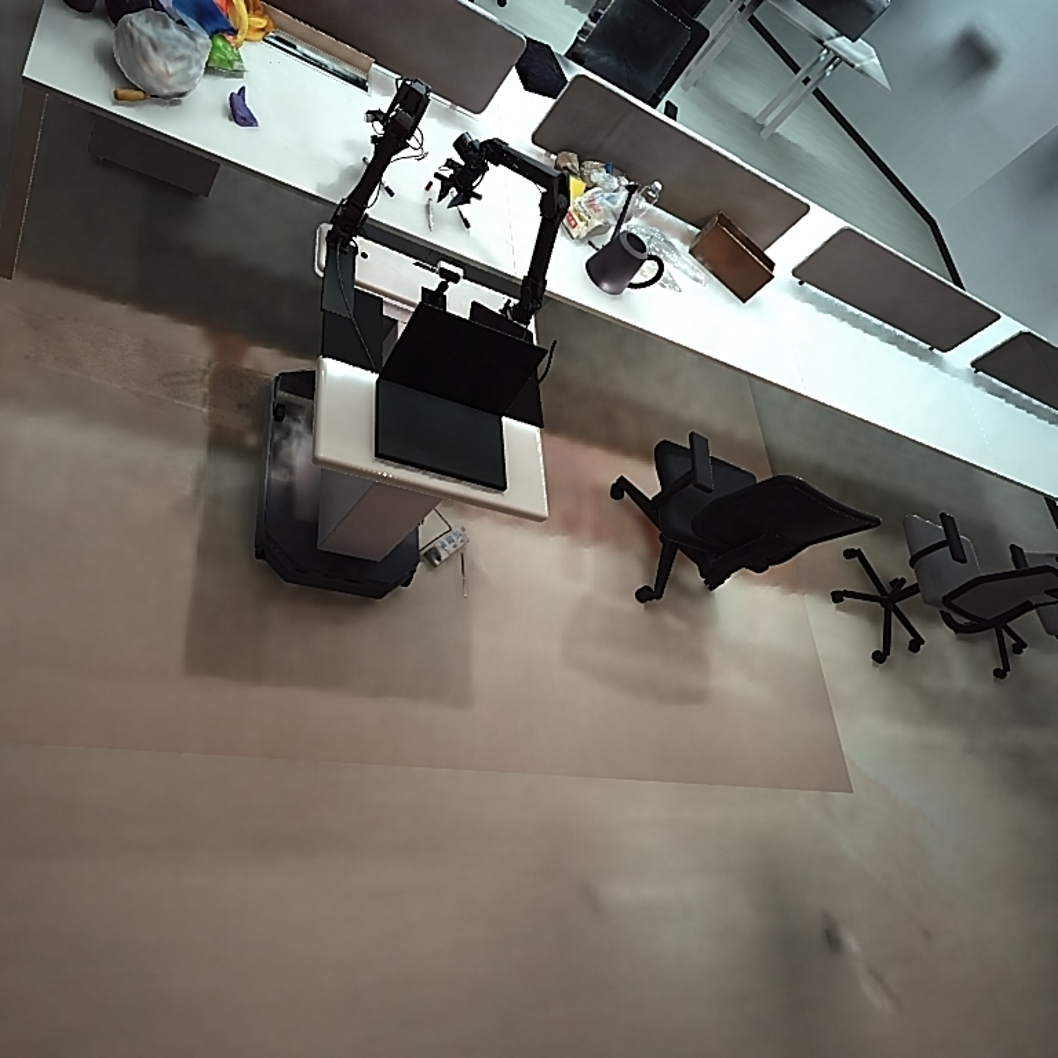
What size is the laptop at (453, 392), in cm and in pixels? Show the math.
Physical span ~ 39.3 cm
Edge pixels: (429, 471), (475, 322)
Apparent span = sqrt((475 - 429)**2 + (471 - 322)**2) = 156 px
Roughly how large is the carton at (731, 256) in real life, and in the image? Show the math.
Physical span ~ 34.6 cm
Edge pixels: (701, 228), (763, 287)
Apparent span = sqrt((763 - 701)**2 + (287 - 228)**2) = 86 px
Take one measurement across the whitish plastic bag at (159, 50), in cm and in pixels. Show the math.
Physical span ~ 19.1 cm
Edge pixels: (139, 87), (175, 22)
Apparent span = sqrt((175 - 139)**2 + (87 - 22)**2) = 74 px
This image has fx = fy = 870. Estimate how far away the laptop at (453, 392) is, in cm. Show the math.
Distance from the camera = focal length * physical span / apparent span = 870 * 39.3 / 156 = 219.2 cm
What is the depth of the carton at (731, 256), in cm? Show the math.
Distance from the camera = focal length * physical span / apparent span = 870 * 34.6 / 86 = 350.0 cm
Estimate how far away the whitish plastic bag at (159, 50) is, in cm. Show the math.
Distance from the camera = focal length * physical span / apparent span = 870 * 19.1 / 74 = 224.6 cm
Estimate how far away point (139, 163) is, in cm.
301.8
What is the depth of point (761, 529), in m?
3.161
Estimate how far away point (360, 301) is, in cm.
237.2
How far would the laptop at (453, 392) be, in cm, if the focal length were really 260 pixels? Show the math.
Distance from the camera = focal length * physical span / apparent span = 260 * 39.3 / 156 = 65.5 cm
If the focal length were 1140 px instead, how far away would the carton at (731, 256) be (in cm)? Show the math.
Distance from the camera = focal length * physical span / apparent span = 1140 * 34.6 / 86 = 458.7 cm
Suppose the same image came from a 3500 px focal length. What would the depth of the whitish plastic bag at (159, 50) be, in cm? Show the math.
Distance from the camera = focal length * physical span / apparent span = 3500 * 19.1 / 74 = 903.4 cm
